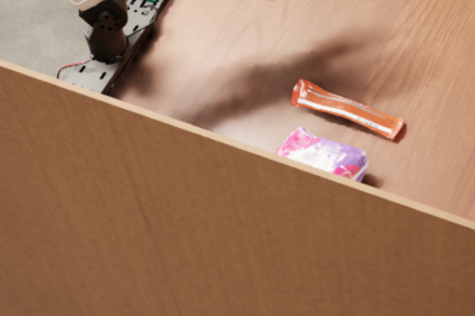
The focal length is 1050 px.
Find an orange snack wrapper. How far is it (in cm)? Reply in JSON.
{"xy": [351, 108], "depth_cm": 164.3}
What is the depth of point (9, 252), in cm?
102.2
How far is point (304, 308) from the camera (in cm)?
80.7
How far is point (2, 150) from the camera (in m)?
0.84
